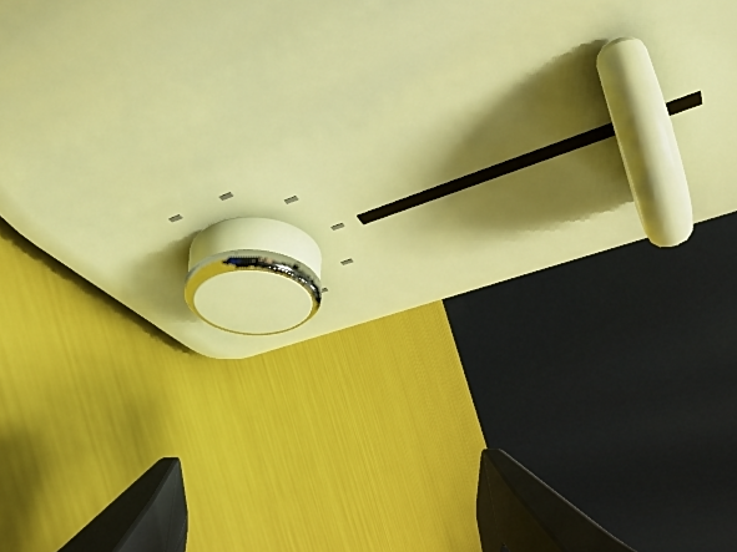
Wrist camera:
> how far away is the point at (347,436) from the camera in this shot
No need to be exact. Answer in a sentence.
The range from the camera to the point at (347,436) is 27 centimetres.
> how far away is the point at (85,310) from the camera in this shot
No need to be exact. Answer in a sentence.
The range from the camera to the point at (85,310) is 16 centimetres.
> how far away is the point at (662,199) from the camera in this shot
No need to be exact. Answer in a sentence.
The range from the camera to the point at (662,199) is 11 centimetres.
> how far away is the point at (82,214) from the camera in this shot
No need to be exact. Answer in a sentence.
The range from the camera to the point at (82,214) is 13 centimetres.
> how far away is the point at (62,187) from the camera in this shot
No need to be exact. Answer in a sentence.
The range from the camera to the point at (62,187) is 13 centimetres.
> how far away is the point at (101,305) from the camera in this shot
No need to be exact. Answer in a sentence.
The range from the camera to the point at (101,305) is 17 centimetres.
